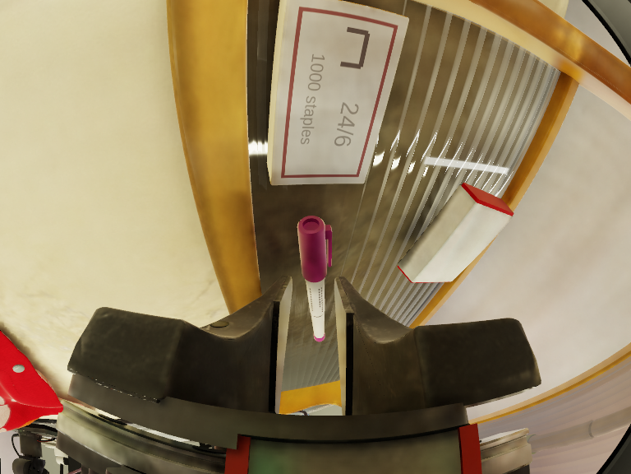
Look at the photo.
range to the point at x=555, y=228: 6.8 in
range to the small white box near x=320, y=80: 2.5 in
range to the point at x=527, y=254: 8.2 in
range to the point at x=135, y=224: 3.8 in
